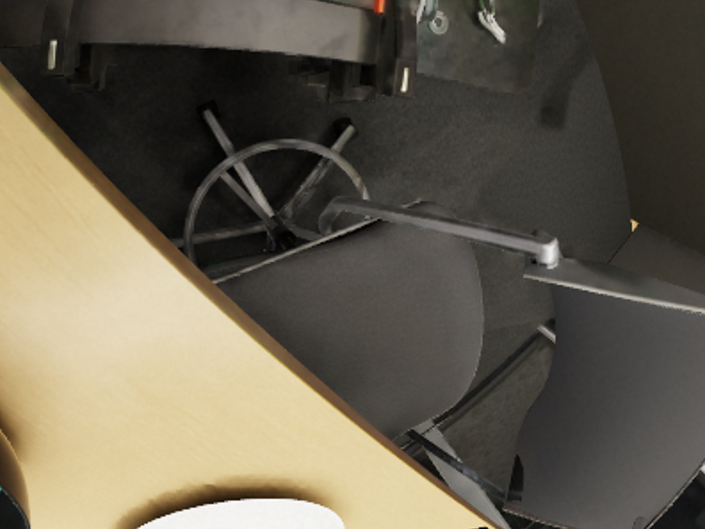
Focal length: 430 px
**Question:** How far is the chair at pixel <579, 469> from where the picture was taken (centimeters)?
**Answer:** 53.0 cm.

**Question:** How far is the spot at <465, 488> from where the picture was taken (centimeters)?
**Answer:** 97.7 cm.

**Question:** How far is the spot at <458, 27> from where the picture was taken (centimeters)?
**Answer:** 32.6 cm.

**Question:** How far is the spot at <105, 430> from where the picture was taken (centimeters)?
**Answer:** 24.0 cm.

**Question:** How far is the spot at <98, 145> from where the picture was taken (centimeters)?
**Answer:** 99.0 cm.

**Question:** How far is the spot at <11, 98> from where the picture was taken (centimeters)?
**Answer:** 14.1 cm.

